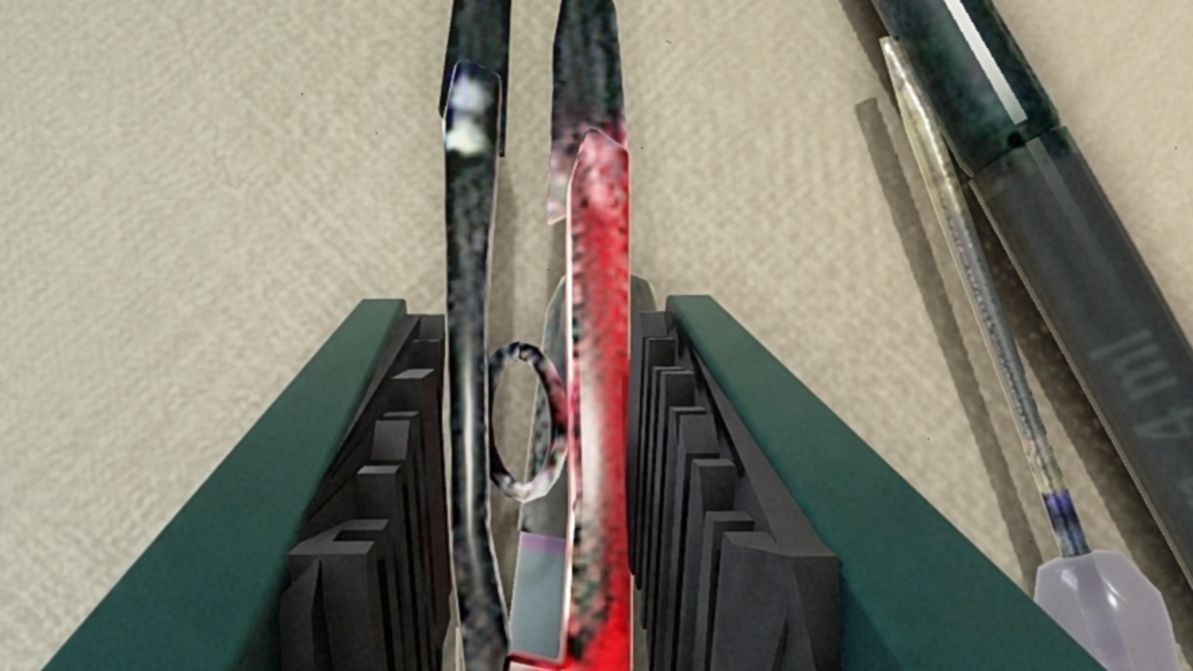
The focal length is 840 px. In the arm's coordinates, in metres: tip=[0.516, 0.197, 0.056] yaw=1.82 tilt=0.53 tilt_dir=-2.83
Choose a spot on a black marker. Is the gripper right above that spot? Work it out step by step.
Black marker: at (1142, 340)
Where the gripper would land: (540, 453)
Offset right in the picture: about 0.082 m
Offset up in the picture: about 0.015 m
Picture right, in the arm's axes = (cos(yaw), sin(yaw)) = (cos(1.82), sin(1.82)) = (-0.247, 0.969)
Picture up, in the arm's axes = (-sin(yaw), cos(yaw)) = (-0.969, -0.247)
Move = offset right * picture right + offset up * picture up = 0.082 * (-0.247, 0.969) + 0.015 * (-0.969, -0.247) = (-0.035, 0.076) m
Goal = tip + move = (0.516, 0.197) + (-0.035, 0.076) = (0.481, 0.273) m
Length of the move = sqrt((-0.035)^2 + 0.076^2) = 0.084 m
Lined up (within 0.02 m)? 0.084 >= 0.02, so no
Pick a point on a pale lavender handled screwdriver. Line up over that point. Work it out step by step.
Pale lavender handled screwdriver: at (1094, 589)
Where the gripper would land: (540, 453)
Offset right in the picture: about 0.073 m
Offset up in the picture: about -0.018 m
Picture right, in the arm's axes = (cos(yaw), sin(yaw)) = (cos(1.82), sin(1.82)) = (-0.247, 0.969)
Picture up, in the arm's axes = (-sin(yaw), cos(yaw)) = (-0.969, -0.247)
Move = offset right * picture right + offset up * picture up = 0.073 * (-0.247, 0.969) + (-0.018) * (-0.969, -0.247) = (-0.001, 0.075) m
Goal = tip + move = (0.516, 0.197) + (-0.001, 0.075) = (0.515, 0.272) m
Length of the move = sqrt((-0.001)^2 + 0.075^2) = 0.075 m
Lined up before moving (within 0.02 m)? 0.075 >= 0.02, so no
